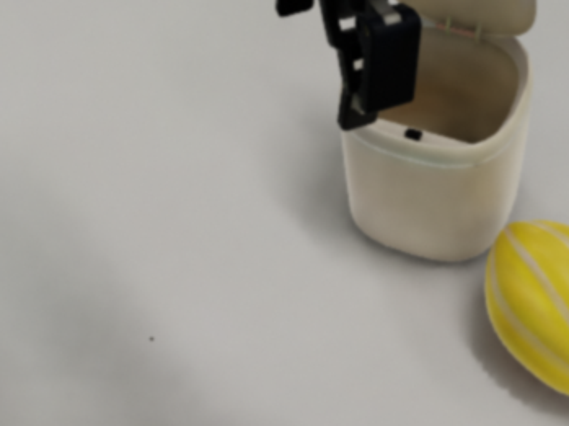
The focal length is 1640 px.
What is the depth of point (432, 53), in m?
1.261
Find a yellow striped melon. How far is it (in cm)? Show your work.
Position in the image: (555, 323)
Edges: (565, 223), (565, 392)
Span in pixels = 392 − 223 = 169 px
Actual span ≈ 11.7 cm
Depth = focal length × actual span ÷ span in pixels = 1640 × 11.7 ÷ 169 = 113.5 cm
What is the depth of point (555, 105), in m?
1.335
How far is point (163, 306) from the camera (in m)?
1.235
